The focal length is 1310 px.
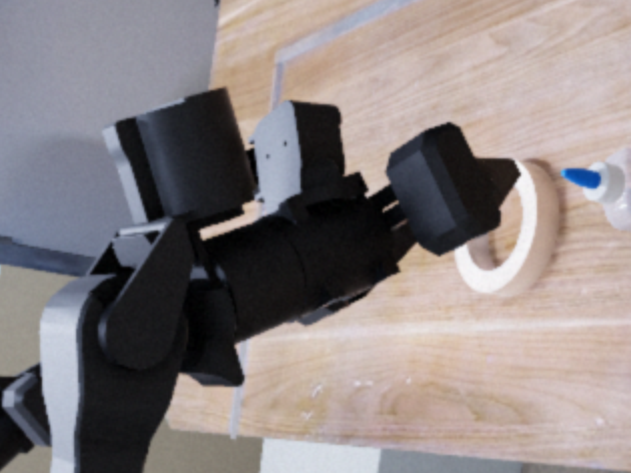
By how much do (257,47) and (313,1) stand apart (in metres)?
0.146

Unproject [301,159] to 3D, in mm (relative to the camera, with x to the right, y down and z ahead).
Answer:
(-8, -42, 710)

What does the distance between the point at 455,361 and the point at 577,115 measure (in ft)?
0.817

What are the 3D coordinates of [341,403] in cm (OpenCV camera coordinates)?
(2.7, 17.0, 133.0)

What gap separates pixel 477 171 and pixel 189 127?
15.1cm

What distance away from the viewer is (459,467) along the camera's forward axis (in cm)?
236.8

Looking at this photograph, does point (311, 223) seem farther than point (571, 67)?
No

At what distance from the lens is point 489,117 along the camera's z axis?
1.187m

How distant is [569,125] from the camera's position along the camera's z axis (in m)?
1.082

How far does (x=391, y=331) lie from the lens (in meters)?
1.271

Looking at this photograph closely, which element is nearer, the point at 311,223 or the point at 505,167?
the point at 311,223

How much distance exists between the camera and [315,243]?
27.22 inches

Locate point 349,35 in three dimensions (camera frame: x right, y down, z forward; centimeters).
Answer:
(3.8, -22.6, 146.0)

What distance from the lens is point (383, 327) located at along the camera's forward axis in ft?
4.216

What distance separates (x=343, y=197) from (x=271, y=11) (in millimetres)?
989

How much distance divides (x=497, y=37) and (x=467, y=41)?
0.049 metres

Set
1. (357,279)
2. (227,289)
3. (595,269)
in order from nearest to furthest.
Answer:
1. (227,289)
2. (357,279)
3. (595,269)

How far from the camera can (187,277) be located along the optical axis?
63.7cm

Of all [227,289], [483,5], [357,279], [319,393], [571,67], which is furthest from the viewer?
[319,393]

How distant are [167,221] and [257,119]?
39.69 inches

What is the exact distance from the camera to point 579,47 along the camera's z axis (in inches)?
42.85

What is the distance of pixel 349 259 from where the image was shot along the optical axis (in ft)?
2.305

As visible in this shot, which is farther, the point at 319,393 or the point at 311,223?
the point at 319,393
